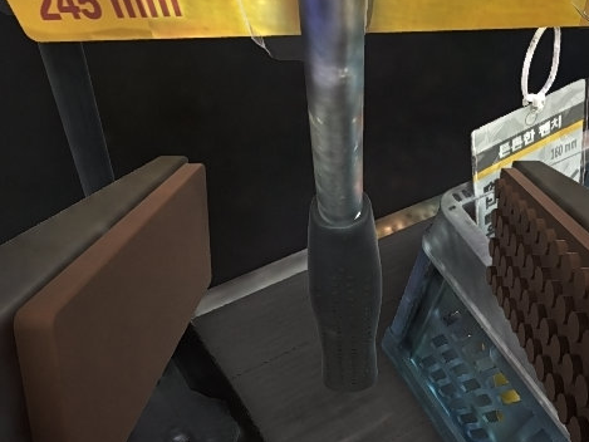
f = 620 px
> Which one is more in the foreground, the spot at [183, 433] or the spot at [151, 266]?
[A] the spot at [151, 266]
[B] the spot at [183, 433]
A
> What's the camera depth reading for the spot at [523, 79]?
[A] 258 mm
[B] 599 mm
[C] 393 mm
A
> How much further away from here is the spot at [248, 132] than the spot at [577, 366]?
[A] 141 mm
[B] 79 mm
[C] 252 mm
C
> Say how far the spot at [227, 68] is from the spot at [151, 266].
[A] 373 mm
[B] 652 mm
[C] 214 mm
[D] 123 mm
C
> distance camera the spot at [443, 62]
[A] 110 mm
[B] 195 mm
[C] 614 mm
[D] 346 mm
D
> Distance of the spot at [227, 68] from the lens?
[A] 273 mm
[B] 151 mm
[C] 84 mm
A
